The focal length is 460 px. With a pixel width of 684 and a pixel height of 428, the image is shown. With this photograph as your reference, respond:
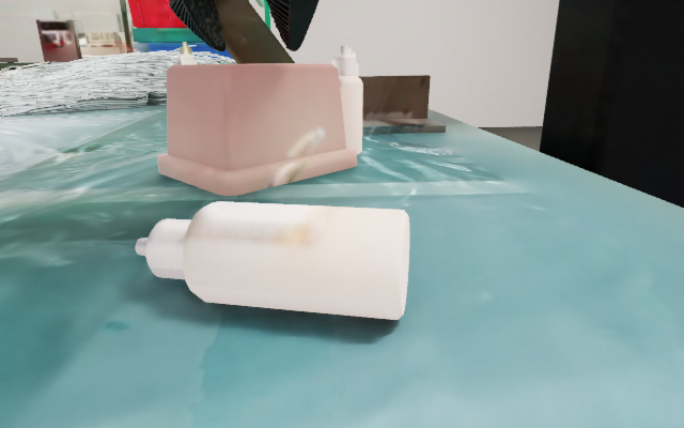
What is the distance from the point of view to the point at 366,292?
149mm

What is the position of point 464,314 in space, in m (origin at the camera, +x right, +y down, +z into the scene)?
(0.045, 0.037, 0.169)

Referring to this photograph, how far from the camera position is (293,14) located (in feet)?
0.971

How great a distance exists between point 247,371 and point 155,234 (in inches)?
2.63

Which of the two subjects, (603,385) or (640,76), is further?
(640,76)

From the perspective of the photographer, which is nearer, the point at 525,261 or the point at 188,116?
the point at 525,261

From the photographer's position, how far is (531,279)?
0.194 metres

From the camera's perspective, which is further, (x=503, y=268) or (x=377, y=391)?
(x=503, y=268)

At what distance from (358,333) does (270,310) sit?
35 millimetres

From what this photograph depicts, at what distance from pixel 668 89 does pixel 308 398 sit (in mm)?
639

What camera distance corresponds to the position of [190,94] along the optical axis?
33.4 centimetres

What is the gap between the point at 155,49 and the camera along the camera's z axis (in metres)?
1.682

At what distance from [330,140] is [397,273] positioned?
24.6 cm

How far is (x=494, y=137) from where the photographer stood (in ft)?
1.768

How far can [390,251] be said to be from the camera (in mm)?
146

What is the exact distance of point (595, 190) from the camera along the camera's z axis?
322mm

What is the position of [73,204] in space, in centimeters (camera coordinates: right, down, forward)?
(-17.4, -0.6, 29.8)

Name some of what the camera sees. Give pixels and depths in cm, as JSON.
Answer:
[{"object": "squeeze bottle", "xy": [228, 250], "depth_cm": 15.7}, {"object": "pink container", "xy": [250, 116], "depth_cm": 32.0}, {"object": "brown angled metal bracket", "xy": [388, 116], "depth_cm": 62.6}]
